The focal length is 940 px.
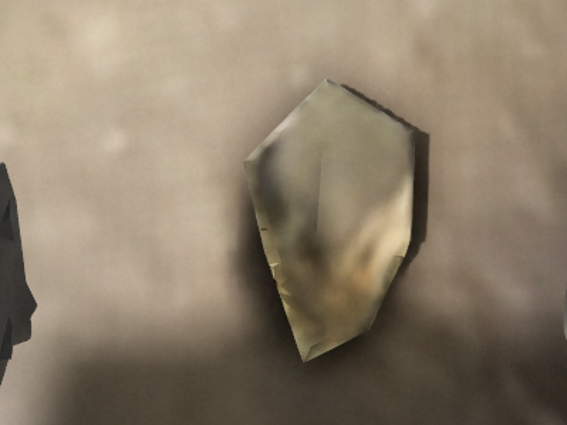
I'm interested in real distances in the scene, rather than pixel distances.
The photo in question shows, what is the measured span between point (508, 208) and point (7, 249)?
79 millimetres

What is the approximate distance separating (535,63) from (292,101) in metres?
0.03

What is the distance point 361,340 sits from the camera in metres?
0.13

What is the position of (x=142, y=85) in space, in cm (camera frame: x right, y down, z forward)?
(-1.9, -1.7, 13.0)

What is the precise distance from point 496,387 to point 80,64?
0.07 metres

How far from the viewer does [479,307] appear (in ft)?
0.41

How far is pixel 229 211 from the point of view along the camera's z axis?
0.420ft

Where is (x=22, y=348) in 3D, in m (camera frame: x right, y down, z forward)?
(-0.035, 0.018, 0.126)

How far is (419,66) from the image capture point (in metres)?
0.13

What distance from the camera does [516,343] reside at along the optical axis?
12.6cm

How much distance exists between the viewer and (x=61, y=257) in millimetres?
127

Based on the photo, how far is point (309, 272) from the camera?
0.12 meters

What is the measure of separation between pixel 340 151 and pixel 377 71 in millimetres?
18

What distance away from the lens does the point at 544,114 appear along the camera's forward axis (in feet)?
0.42
